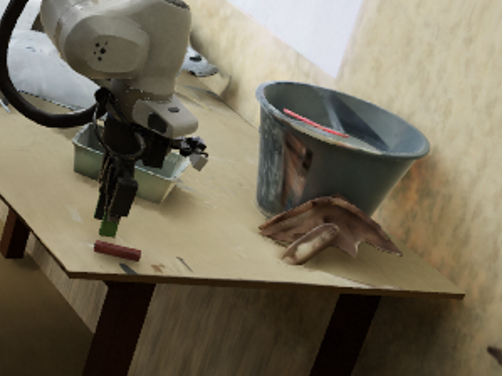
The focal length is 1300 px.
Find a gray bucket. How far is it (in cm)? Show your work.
Pixel: (346, 148)
Edge pixels: (258, 150), (429, 150)
Size in pixels = 429 − 258 = 171 px
Real size ≈ 27.8 cm
Distance from the camera = focal length × real size / size in pixels = 1300 × 27.8 / 171 = 211.3 cm
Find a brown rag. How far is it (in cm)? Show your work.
Pixel: (341, 219)
Edge pixels: (260, 234), (377, 224)
Size in pixels = √((377 − 260)² + (234 − 224)²) = 117 px
Real size ≈ 18.8 cm
Distance from the camera = focal length × real size / size in pixels = 1300 × 18.8 / 117 = 208.9 cm
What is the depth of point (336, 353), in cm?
225.5
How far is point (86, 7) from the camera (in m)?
1.705
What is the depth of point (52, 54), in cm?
230.4
